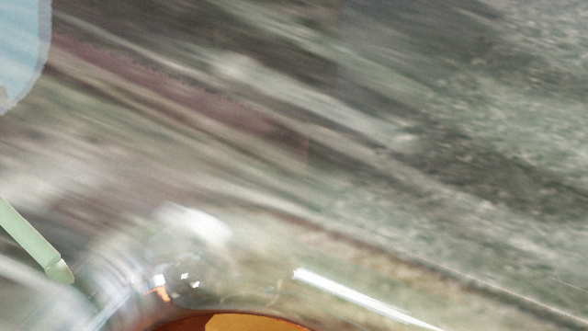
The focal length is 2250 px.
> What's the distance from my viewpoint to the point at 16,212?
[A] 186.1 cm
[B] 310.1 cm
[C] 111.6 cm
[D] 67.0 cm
D
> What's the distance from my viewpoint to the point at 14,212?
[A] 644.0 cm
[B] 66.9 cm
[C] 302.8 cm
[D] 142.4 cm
B
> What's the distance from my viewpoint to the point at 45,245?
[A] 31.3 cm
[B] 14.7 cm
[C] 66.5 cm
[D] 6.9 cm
C
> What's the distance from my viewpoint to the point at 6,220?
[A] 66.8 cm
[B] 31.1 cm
A
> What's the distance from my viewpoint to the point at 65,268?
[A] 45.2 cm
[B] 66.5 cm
B
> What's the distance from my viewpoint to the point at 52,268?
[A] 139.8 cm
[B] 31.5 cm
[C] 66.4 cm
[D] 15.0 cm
C
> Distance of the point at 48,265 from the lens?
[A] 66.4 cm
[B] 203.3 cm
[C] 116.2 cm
A
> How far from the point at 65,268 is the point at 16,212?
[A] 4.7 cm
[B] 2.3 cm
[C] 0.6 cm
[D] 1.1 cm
B
